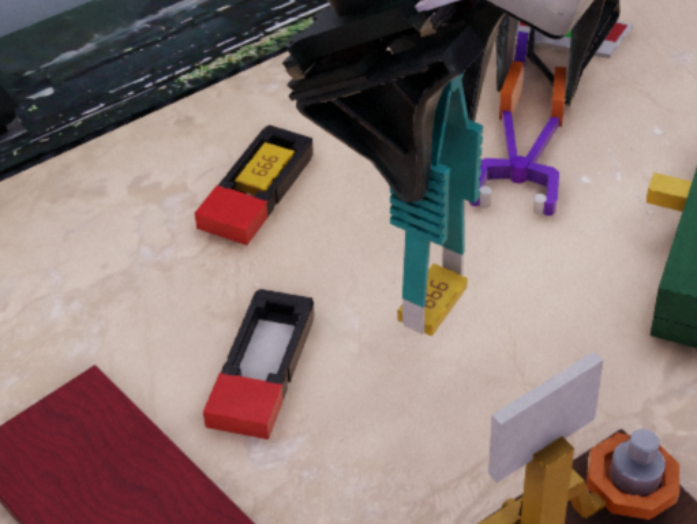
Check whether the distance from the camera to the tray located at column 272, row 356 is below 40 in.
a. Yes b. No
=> a
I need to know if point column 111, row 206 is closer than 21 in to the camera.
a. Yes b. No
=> b
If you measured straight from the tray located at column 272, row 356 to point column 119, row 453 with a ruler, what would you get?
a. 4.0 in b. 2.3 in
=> a
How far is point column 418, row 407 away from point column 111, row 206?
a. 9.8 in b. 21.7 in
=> a
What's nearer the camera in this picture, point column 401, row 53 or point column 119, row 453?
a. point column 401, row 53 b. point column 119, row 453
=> a
